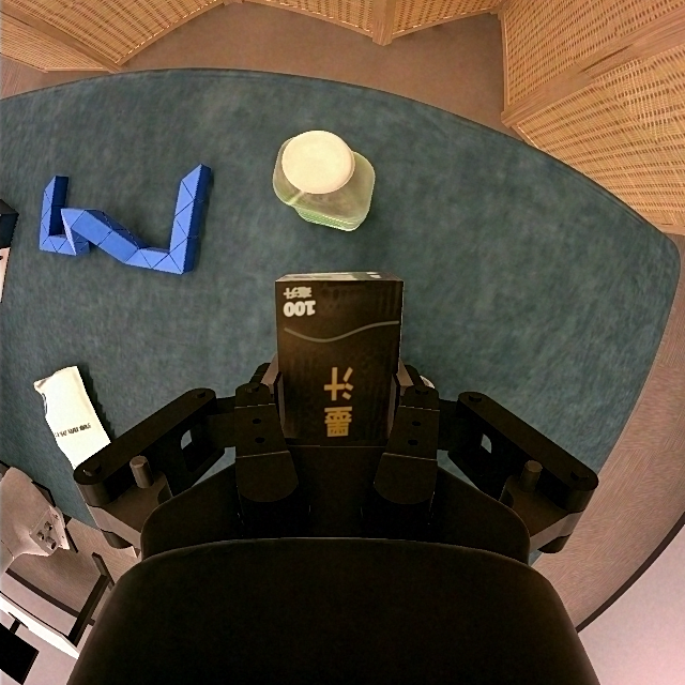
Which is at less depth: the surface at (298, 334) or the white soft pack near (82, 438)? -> surface at (298, 334)
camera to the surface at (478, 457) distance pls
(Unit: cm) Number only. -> 11
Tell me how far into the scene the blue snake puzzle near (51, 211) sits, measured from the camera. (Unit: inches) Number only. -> 10
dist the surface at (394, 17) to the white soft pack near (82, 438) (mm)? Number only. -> 1195
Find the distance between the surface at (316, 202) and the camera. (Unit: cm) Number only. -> 16
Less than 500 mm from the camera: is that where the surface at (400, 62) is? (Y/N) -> N
